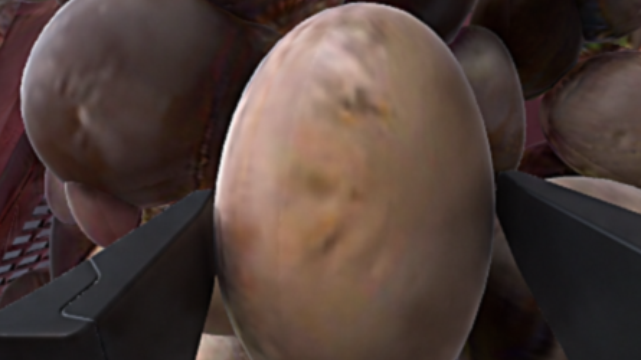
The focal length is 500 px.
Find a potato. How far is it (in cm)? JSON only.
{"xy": [406, 216], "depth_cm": 8.9}
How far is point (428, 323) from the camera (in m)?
0.09
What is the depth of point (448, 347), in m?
0.10
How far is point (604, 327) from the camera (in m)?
0.08
